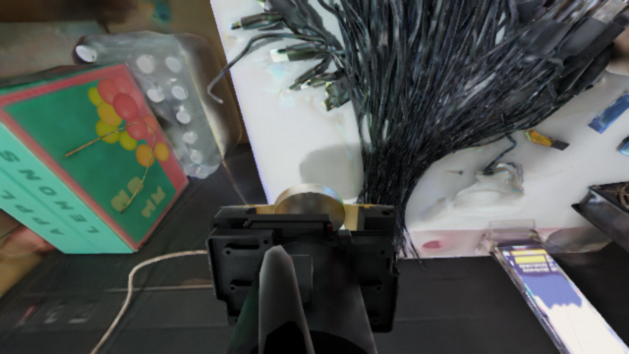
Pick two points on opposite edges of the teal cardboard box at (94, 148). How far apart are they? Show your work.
Actual span ≈ 37.2 cm
Edge pixels: (93, 64), (97, 252)
Span in the image = √((97 − 93)² + (252 − 64)²) = 188 px
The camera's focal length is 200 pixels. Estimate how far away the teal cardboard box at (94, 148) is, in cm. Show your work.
Distance = focal length × actual span / span in the image = 200 × 37.2 / 188 = 39.6 cm
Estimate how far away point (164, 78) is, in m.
0.453
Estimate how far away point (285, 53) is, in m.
0.157
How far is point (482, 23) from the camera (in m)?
0.157
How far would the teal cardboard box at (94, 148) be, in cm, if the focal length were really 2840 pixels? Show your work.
Distance = focal length × actual span / span in the image = 2840 × 37.2 / 188 = 562.0 cm
